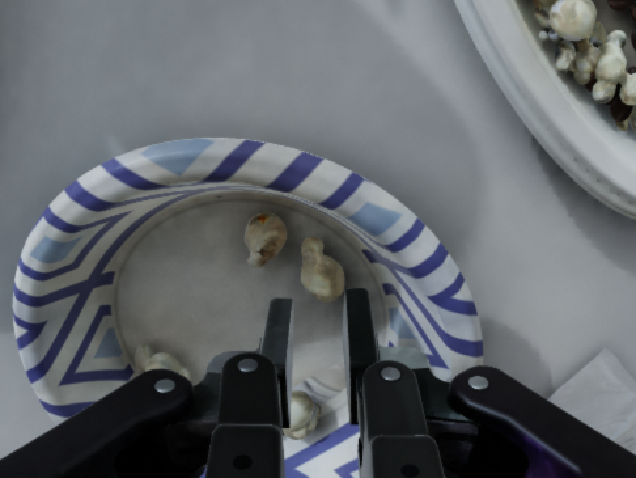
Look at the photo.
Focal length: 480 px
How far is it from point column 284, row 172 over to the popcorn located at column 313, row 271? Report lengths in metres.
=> Around 0.047 m.
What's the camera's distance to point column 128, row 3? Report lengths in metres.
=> Around 0.128 m.
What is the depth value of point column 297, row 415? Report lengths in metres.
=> Around 0.169 m.
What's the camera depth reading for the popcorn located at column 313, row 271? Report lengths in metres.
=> Around 0.149 m.
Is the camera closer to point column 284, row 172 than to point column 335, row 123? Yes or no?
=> Yes.
